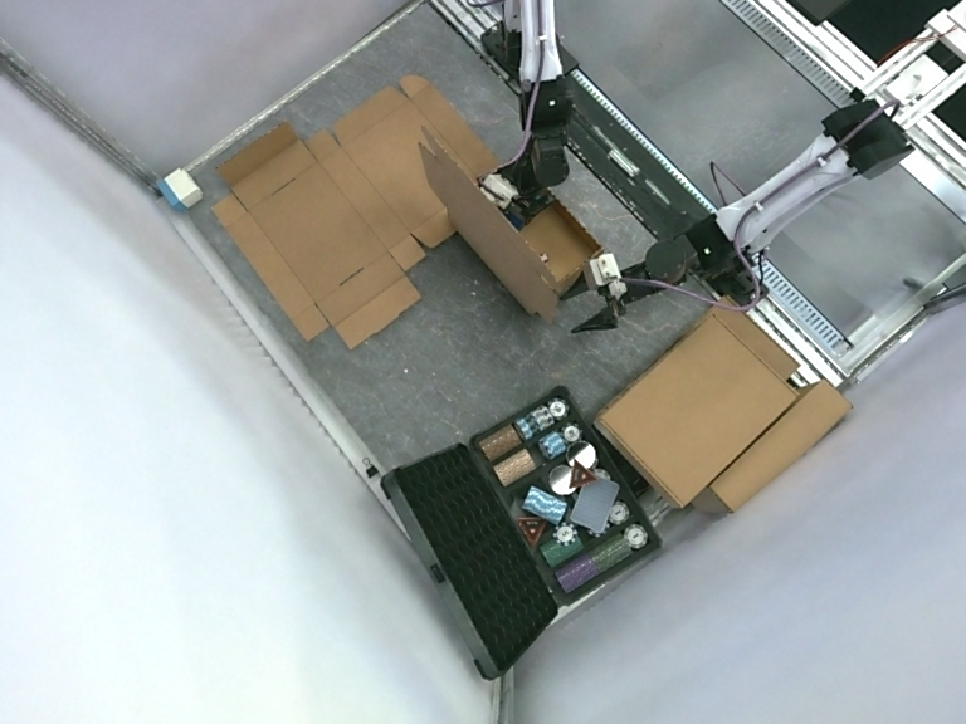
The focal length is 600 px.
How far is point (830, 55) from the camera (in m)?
1.26
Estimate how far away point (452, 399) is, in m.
1.15
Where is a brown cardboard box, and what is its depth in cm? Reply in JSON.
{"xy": [570, 252], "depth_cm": 119.5}
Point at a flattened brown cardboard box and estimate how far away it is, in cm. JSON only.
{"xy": [308, 219], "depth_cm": 123.9}
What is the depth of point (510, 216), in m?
1.18
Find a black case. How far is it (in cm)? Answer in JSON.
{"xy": [457, 532], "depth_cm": 94.3}
